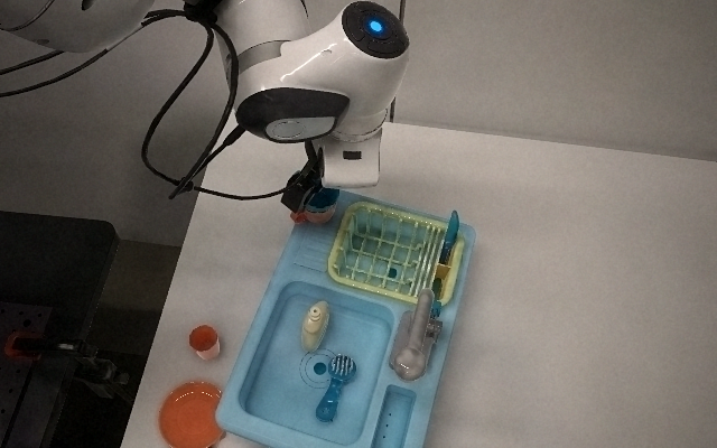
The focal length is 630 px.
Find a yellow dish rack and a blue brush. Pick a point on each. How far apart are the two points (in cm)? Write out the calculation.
Yellow dish rack: pixel (449, 270), depth: about 91.7 cm
Blue brush: pixel (342, 366), depth: about 87.4 cm
Offset in the image plane: about 20.2 cm
Depth offset = 91.7 - 87.4 = 4.3 cm
Straight-line distance = sqrt(offset in the image plane^2 + depth offset^2) = sqrt(20.2^2 + 4.3^2) = 20.7 cm
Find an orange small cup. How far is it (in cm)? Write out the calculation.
Location: (202, 339)
Edges: (193, 329), (218, 353)
Apparent size = sqrt((218 - 193)^2 + (353 - 329)^2) = 35 px
Actual size: about 5.2 cm
Distance = focal length * actual size / apparent size = 630 * 5.2 / 35 = 93.6 cm
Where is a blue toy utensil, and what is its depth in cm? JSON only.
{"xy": [453, 226], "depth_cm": 93.8}
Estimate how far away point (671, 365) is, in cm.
96.0
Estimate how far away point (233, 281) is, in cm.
101.1
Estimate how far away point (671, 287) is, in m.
1.027
